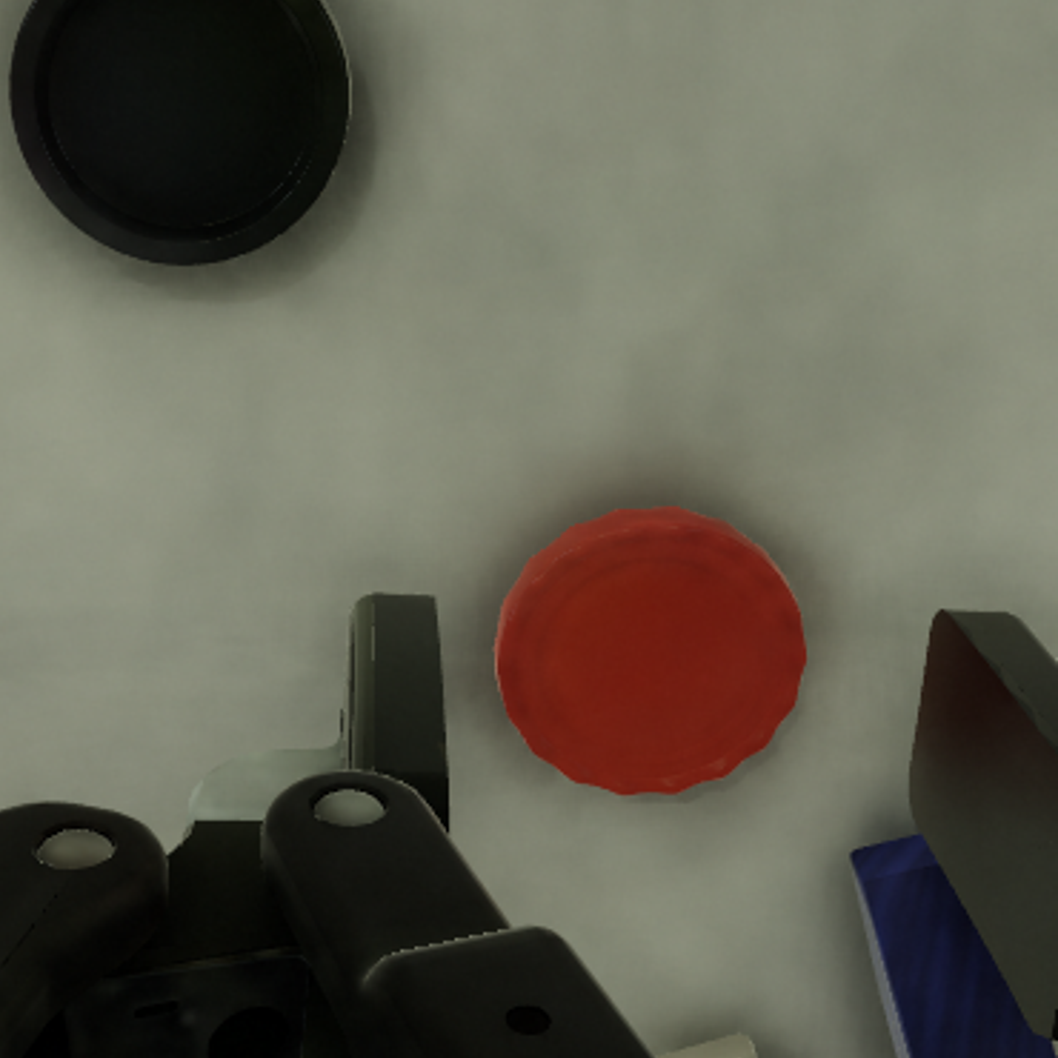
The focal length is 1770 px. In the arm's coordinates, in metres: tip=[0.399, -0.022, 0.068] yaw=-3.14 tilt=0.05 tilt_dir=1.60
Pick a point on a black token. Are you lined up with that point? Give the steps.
Black token: pixel (175, 138)
Where the gripper would land: (642, 618)
Gap right in the image ≈ -0.048 m
Gap up in the image ≈ 0.050 m
Image right, in the arm's axes = (cos(yaw), sin(yaw)) = (cos(-3.14), sin(-3.14)) = (-1.000, -0.002)
Image up, in the arm's axes = (-sin(yaw), cos(yaw)) = (0.002, -1.000)
Move = gap right * image right + gap up * image up = -0.048 * (-1.000, -0.002) + 0.050 * (0.002, -1.000) = (0.048, -0.050) m
Goal = tip + move = (0.399, -0.022) + (0.048, -0.050) = (0.447, -0.072) m
Length of the move = sqrt(0.048^2 + (-0.050)^2) = 0.069 m
Lined up (within 0.02 m)? 0.069 >= 0.02, so no
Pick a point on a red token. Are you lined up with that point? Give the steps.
Red token: pixel (584, 670)
Where the gripper would land: (642, 618)
Gap right in the image ≈ -0.005 m
Gap up in the image ≈ -0.006 m
Image right, in the arm's axes = (cos(yaw), sin(yaw)) = (cos(-3.14), sin(-3.14)) = (-1.000, -0.002)
Image up, in the arm's axes = (-sin(yaw), cos(yaw)) = (0.002, -1.000)
Move = gap right * image right + gap up * image up = -0.005 * (-1.000, -0.002) + (-0.006) * (0.002, -1.000) = (0.005, 0.006) m
Goal = tip + move = (0.399, -0.022) + (0.005, 0.006) = (0.404, -0.016) m
Length of the move = sqrt(0.005^2 + 0.006^2) = 0.008 m
Lined up (within 0.02 m)? 0.008 < 0.02, so yes
